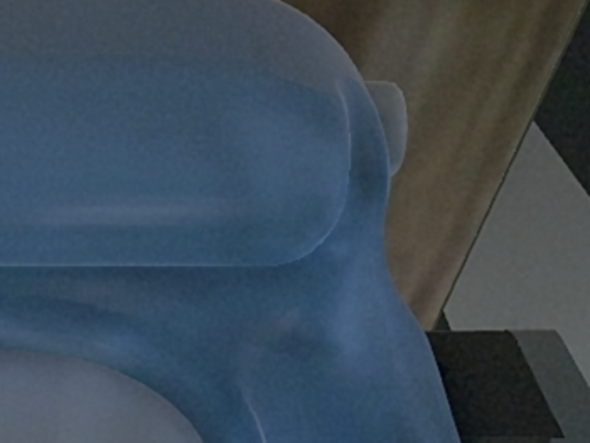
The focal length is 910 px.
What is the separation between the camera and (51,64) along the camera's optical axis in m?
0.061

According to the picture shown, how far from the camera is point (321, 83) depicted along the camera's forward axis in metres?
0.065

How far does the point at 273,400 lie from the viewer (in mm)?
82

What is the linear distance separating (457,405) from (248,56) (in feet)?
0.138

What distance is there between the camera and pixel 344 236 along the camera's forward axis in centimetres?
7.4

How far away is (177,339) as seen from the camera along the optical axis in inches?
3.04

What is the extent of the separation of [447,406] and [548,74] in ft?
0.221

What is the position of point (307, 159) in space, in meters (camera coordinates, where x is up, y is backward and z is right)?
(0.004, -0.062, 0.001)

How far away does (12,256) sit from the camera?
63 mm

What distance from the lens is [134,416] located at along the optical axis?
0.242ft

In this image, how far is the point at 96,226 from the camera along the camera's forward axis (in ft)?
0.201

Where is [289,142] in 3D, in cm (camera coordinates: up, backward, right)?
(0.5, -6.1, 0.0)

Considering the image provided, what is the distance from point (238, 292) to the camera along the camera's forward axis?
7.5 cm

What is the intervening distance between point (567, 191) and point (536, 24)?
1133 mm

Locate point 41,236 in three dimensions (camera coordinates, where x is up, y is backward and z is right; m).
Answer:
(-0.001, -0.061, -0.018)
